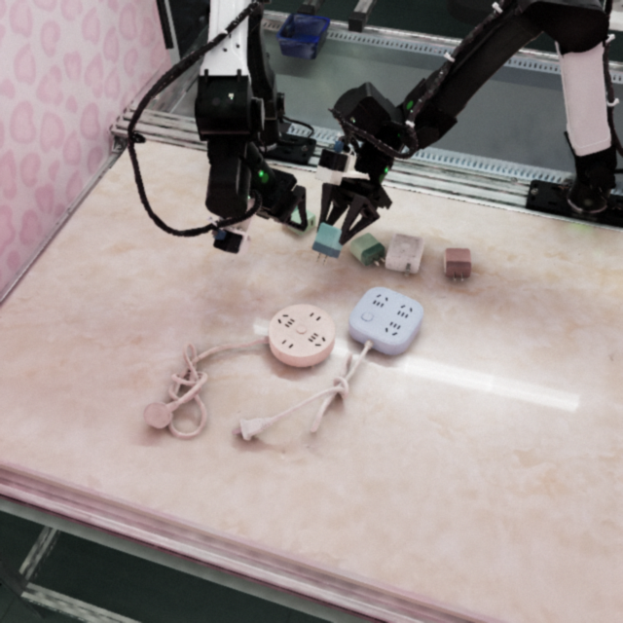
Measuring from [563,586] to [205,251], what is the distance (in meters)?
0.745

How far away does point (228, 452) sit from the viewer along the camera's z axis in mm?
995

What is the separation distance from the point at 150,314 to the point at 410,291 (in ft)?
1.369

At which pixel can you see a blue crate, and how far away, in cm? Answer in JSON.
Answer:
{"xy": [313, 32], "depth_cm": 165.8}

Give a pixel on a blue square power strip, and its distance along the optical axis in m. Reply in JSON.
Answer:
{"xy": [393, 316], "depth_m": 1.101}

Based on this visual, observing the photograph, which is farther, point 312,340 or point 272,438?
point 312,340

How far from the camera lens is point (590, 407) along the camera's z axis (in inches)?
40.47

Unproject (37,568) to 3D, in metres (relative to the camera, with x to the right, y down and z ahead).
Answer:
(-0.578, 0.544, 1.536)

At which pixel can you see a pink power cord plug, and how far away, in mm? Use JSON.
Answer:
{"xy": [157, 419], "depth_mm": 1000}

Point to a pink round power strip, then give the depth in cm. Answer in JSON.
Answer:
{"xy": [310, 347], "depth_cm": 107.0}

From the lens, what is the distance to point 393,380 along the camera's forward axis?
1065 millimetres

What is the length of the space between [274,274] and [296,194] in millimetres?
163

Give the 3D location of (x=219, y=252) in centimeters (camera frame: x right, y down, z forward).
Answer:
(-15.7, -10.0, 124.0)

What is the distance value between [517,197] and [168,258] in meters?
0.629

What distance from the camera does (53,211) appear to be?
4.451 feet

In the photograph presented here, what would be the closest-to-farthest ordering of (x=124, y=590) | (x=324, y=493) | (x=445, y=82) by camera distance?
1. (x=324, y=493)
2. (x=445, y=82)
3. (x=124, y=590)

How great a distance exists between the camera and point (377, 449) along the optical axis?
99.3 centimetres

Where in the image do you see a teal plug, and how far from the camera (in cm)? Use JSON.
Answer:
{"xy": [322, 239], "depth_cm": 113.5}

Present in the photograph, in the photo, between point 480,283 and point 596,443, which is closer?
point 596,443

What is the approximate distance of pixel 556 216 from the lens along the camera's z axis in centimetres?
127.7

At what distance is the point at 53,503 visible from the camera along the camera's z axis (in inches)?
38.28

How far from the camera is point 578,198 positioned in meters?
1.248

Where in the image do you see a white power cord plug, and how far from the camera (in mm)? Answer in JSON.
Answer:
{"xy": [253, 424], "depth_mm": 993}
